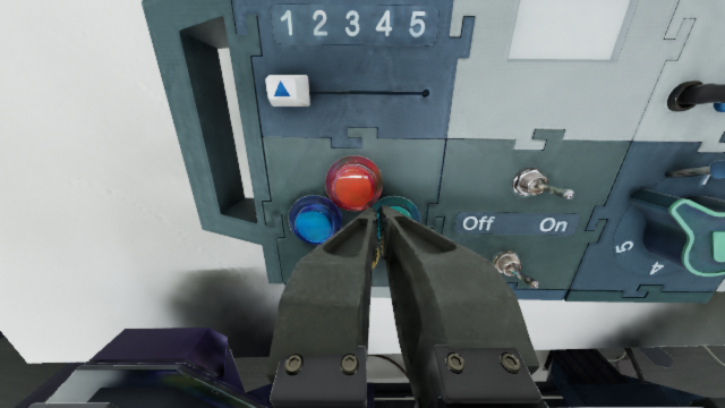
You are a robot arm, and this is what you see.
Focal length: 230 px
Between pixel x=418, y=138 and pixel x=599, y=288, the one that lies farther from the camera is pixel x=599, y=288.
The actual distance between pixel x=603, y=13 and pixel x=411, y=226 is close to 13 cm.
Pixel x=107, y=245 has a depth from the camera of 24 cm.
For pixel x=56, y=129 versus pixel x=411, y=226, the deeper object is pixel x=56, y=129.
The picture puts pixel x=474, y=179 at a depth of 13 cm.
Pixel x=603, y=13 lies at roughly 10 cm from the camera.
